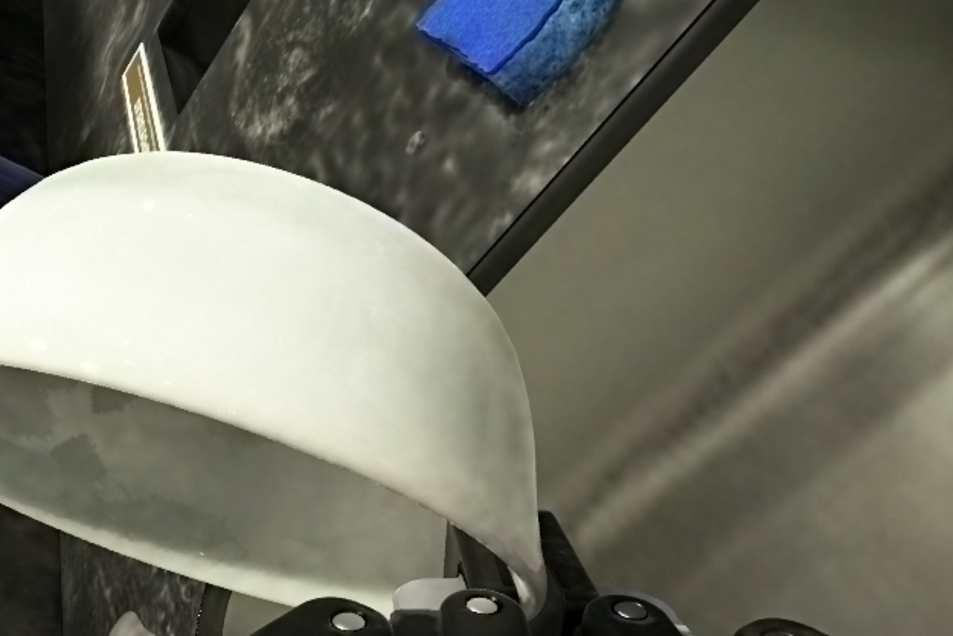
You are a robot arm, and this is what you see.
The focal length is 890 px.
the blue sponge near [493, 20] from gripper fingertips - 8.3 inches
